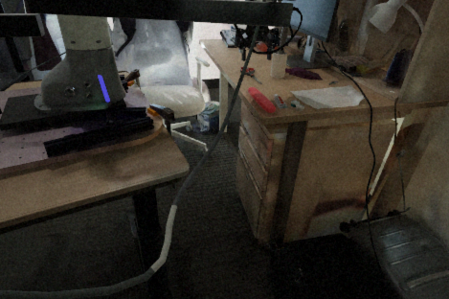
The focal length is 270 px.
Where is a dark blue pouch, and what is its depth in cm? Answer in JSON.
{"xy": [398, 60], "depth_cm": 107.8}
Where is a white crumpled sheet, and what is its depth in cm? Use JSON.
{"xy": [317, 100], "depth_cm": 102.6}
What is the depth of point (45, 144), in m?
0.555
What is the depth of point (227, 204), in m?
1.589
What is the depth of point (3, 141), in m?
0.599
